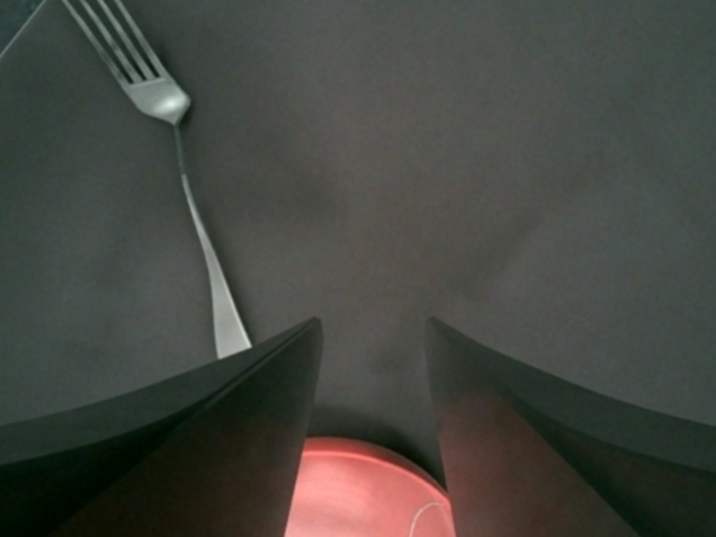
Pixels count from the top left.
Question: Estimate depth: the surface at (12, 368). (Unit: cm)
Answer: 19.5

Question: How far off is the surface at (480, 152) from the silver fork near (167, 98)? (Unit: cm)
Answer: 14.9

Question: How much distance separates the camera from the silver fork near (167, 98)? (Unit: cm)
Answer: 15.7

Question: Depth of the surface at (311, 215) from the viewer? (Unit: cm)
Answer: 17.2

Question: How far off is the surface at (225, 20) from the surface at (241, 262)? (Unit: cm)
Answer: 11.1

